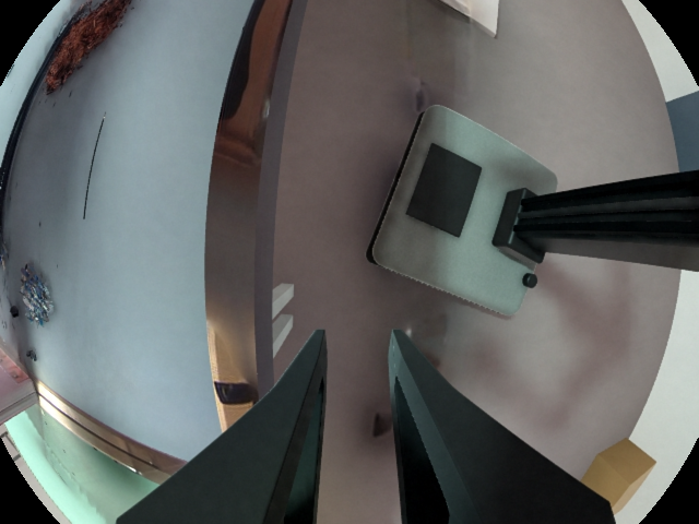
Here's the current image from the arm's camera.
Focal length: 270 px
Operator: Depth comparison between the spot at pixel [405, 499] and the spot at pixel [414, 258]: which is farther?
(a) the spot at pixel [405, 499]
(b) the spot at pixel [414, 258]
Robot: b
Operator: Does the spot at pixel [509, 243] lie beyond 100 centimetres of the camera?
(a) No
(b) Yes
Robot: a
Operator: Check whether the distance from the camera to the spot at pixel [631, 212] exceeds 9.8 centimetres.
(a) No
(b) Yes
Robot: b
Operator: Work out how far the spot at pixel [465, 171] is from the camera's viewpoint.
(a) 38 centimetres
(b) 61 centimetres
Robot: b
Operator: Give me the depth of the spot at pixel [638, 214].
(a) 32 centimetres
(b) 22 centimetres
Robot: b
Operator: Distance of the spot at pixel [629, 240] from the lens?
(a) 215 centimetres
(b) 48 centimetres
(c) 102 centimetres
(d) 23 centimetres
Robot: d
